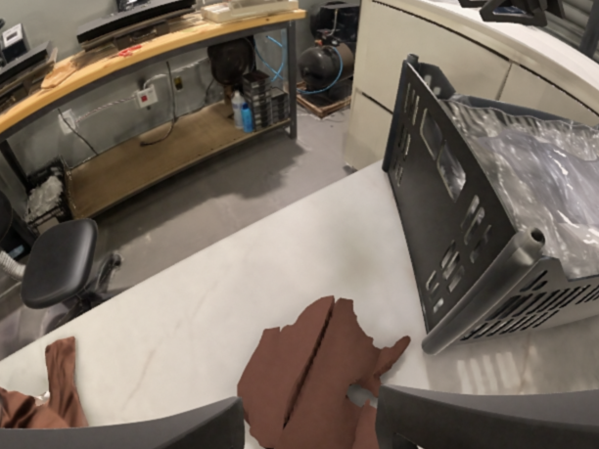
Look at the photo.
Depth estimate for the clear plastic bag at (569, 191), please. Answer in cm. Roughly 26.2 centimetres from the viewpoint.
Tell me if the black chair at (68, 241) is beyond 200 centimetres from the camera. No.
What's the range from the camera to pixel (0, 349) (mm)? It's 993 millimetres away.
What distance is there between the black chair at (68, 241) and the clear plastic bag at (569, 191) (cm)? ~145.5 centimetres
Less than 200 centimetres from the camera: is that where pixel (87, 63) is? Yes.
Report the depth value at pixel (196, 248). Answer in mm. It's 1452 millimetres away.
